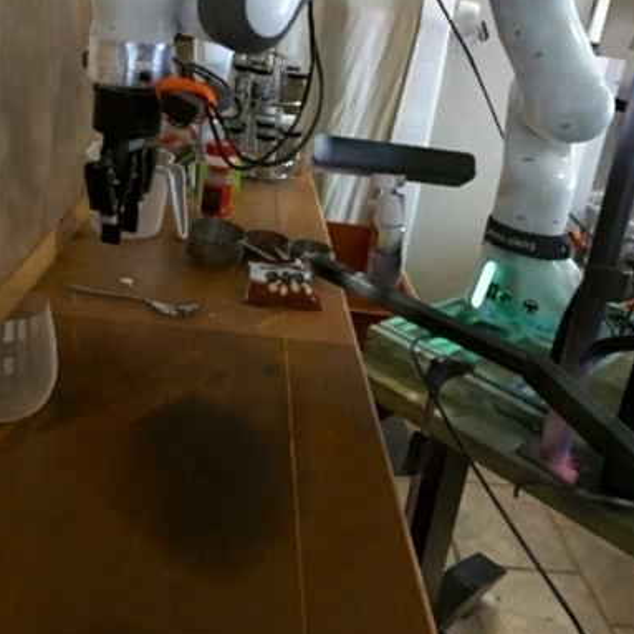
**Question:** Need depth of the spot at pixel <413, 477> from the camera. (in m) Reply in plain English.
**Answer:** It's roughly 0.952 metres from the lens.

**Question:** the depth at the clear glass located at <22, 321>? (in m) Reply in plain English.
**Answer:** The clear glass located at <22, 321> sits about 0.556 metres away.

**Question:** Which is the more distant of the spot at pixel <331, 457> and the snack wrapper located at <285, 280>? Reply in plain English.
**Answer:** Probably the snack wrapper located at <285, 280>.

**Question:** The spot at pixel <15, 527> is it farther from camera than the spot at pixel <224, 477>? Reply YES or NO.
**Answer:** NO.

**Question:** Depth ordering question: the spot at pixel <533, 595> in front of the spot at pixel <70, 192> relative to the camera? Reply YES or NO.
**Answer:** NO.

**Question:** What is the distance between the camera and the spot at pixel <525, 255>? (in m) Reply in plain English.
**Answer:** The spot at pixel <525, 255> sits about 1.050 metres away.

